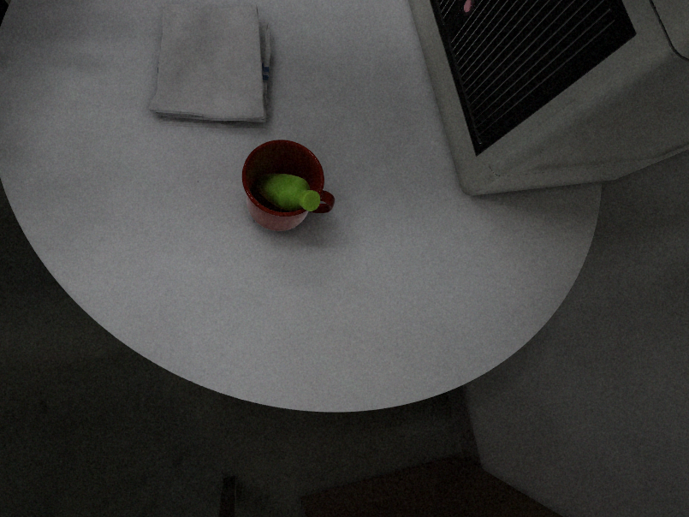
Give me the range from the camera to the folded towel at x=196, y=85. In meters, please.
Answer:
0.431 meters
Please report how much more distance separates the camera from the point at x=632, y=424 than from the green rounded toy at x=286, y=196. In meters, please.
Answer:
0.322 meters
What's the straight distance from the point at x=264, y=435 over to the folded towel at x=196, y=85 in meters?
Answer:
0.997 meters
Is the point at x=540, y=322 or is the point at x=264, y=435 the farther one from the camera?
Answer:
the point at x=264, y=435
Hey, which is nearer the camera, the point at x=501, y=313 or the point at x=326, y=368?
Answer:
the point at x=326, y=368
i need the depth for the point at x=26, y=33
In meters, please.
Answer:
0.400 meters
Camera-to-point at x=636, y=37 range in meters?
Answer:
0.300 meters
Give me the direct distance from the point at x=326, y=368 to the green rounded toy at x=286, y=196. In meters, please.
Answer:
0.212 meters
